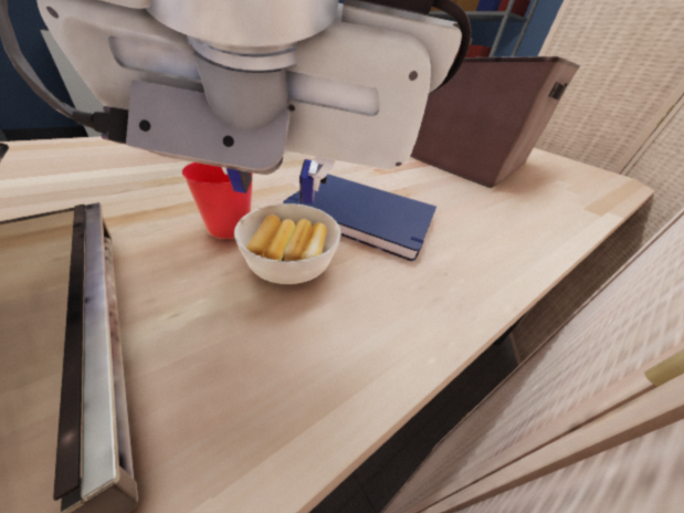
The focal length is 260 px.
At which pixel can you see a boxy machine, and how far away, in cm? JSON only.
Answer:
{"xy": [46, 310], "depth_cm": 17.9}

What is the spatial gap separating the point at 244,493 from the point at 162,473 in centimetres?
5.1

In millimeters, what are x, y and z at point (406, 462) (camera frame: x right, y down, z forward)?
(200, 640, 832)

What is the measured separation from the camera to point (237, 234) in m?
0.265

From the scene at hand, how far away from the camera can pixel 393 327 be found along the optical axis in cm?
26.2

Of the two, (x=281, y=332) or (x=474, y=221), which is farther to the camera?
(x=474, y=221)

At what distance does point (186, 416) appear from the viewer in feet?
0.600

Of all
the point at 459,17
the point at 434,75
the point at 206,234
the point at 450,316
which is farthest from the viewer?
the point at 206,234

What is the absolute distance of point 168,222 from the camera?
350 millimetres

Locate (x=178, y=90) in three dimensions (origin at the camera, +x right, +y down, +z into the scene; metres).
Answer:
(-0.087, -0.089, 0.137)

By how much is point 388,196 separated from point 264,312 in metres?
0.289

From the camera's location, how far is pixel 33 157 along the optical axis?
1.472 feet

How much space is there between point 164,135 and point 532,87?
1.958 ft

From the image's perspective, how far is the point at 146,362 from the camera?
207 millimetres

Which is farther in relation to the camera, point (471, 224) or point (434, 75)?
point (471, 224)

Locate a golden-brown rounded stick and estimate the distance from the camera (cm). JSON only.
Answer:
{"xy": [318, 230], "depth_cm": 30.0}

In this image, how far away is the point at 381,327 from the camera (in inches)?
10.23

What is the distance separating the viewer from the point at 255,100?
130 millimetres

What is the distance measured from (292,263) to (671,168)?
3.335ft
